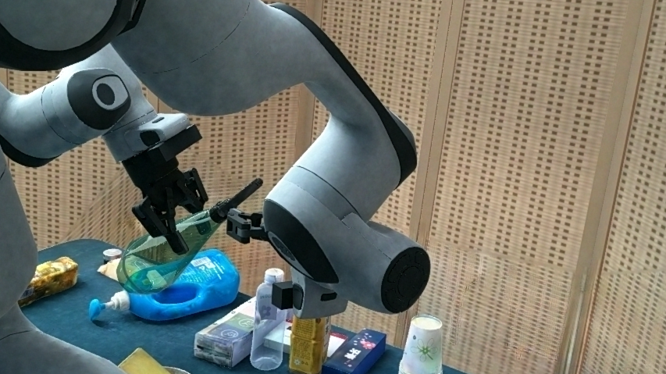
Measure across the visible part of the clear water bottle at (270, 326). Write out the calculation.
Physical size ≈ 5.4 cm
Edges: (253, 325), (284, 328)
Size in pixels = √((284 - 253)² + (328 - 325)²) = 31 px
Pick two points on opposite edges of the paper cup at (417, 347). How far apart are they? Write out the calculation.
Physical size ≈ 6.2 cm
Edges: (405, 347), (441, 347)
Size in pixels = 441 - 405 = 36 px
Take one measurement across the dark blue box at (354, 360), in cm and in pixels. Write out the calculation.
Physical size ≈ 6.1 cm
Edges: (342, 346), (366, 373)
Size in pixels = √((366 - 342)² + (373 - 346)²) = 36 px
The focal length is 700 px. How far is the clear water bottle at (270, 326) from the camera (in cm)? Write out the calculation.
Depth = focal length · physical size / size in pixels = 700 · 5.4 / 31 = 121.9 cm
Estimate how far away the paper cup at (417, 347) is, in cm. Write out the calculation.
Depth = focal length · physical size / size in pixels = 700 · 6.2 / 36 = 120.6 cm
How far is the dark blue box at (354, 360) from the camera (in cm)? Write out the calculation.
Depth = focal length · physical size / size in pixels = 700 · 6.1 / 36 = 118.6 cm
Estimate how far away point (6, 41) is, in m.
0.349
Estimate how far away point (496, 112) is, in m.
1.746
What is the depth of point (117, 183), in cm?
200.3
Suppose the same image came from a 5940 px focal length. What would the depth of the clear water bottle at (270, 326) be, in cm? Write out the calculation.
Depth = focal length · physical size / size in pixels = 5940 · 5.4 / 31 = 1034.7 cm
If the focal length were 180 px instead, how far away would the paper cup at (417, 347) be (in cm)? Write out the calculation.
Depth = focal length · physical size / size in pixels = 180 · 6.2 / 36 = 31.0 cm
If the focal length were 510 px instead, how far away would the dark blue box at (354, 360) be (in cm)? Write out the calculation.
Depth = focal length · physical size / size in pixels = 510 · 6.1 / 36 = 86.4 cm
